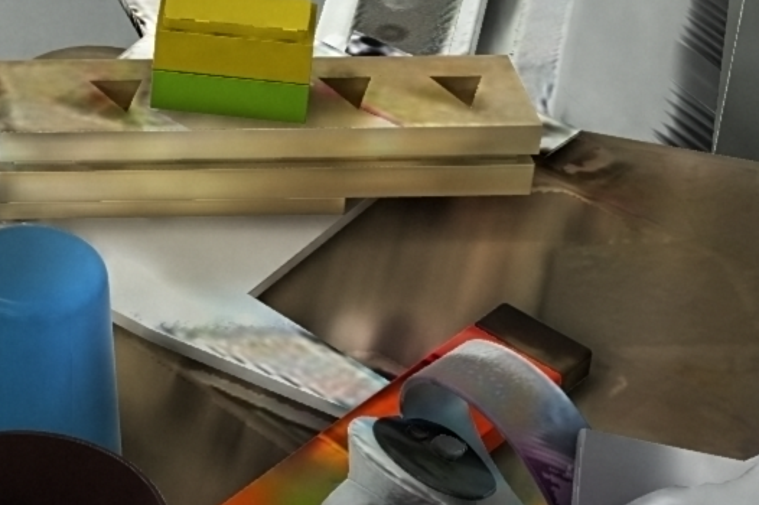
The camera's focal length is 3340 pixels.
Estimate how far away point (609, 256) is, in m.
1.391
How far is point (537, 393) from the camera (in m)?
1.165
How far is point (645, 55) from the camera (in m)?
2.078
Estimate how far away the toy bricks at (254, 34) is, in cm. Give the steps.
Actual size ~ 6.4 cm
Edges: (155, 25), (314, 40)
Apparent size = sqrt((314 - 155)**2 + (40 - 25)**2) = 160 px
Depth = focal length * actual size / apparent size = 3340 * 6.4 / 160 = 133.6 cm
